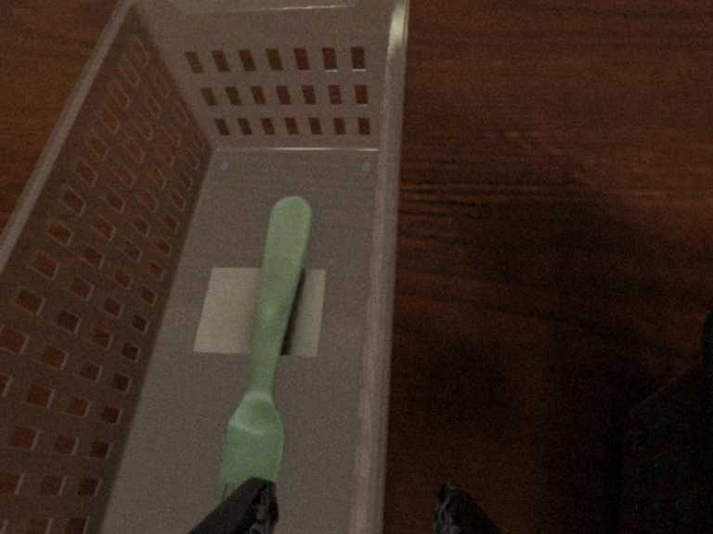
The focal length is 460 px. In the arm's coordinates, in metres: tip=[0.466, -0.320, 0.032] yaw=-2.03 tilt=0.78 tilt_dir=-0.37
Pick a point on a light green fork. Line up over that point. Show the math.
Light green fork: at (246, 453)
Where the gripper would land: (356, 509)
Offset right in the image ≈ -0.054 m
Offset up in the image ≈ 0.015 m
Image right, in the arm's axes = (cos(yaw), sin(yaw)) = (cos(-2.03), sin(-2.03)) = (-0.443, -0.896)
Image up, in the arm's axes = (-sin(yaw), cos(yaw)) = (0.896, -0.443)
Move = offset right * image right + offset up * image up = -0.054 * (-0.443, -0.896) + 0.015 * (0.896, -0.443) = (0.037, 0.042) m
Target = tip + move = (0.466, -0.320) + (0.037, 0.042) = (0.503, -0.278) m
Distance to move = sqrt(0.037^2 + 0.042^2) = 0.056 m
Lined up before moving (within 0.02 m)? 0.056 >= 0.02, so no
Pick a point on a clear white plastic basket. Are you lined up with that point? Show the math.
Clear white plastic basket: at (169, 448)
Where the gripper would land: (356, 509)
Offset right in the image ≈ -0.089 m
Offset up in the image ≈ 0.016 m
Image right, in the arm's axes = (cos(yaw), sin(yaw)) = (cos(-2.03), sin(-2.03)) = (-0.443, -0.896)
Image up, in the arm's axes = (-sin(yaw), cos(yaw)) = (0.896, -0.443)
Move = offset right * image right + offset up * image up = -0.089 * (-0.443, -0.896) + 0.016 * (0.896, -0.443) = (0.054, 0.073) m
Target = tip + move = (0.466, -0.320) + (0.054, 0.073) = (0.520, -0.247) m
Distance to move = sqrt(0.054^2 + 0.073^2) = 0.091 m
Lined up (within 0.02 m)? 0.091 >= 0.02, so no
